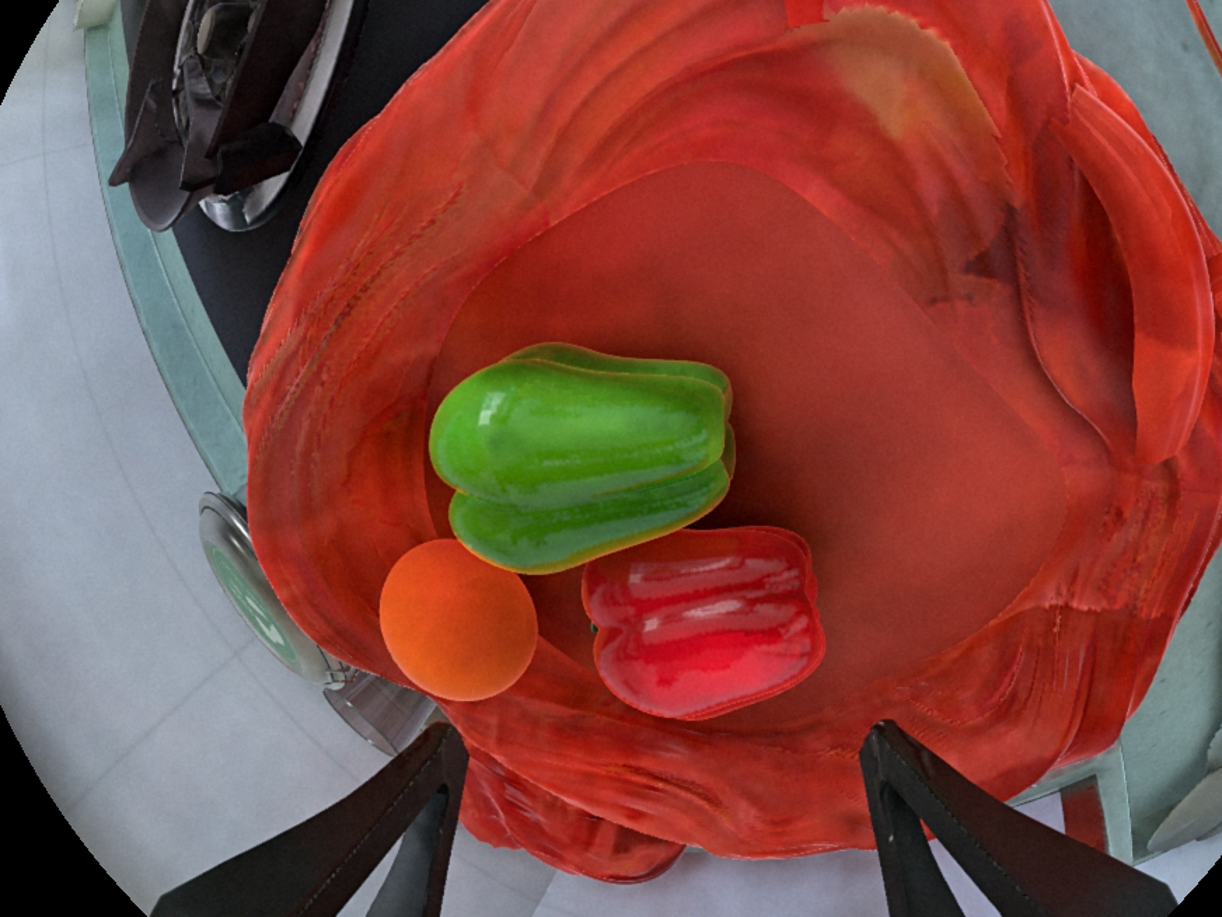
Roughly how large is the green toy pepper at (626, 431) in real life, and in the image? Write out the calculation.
Real size: about 7.4 cm
Opposite edges: (454, 489), (732, 396)
Apparent size = sqrt((732 - 454)^2 + (489 - 396)^2) = 293 px
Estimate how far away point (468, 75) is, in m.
0.101
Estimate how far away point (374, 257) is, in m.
0.129
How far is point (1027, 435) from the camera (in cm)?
13.0
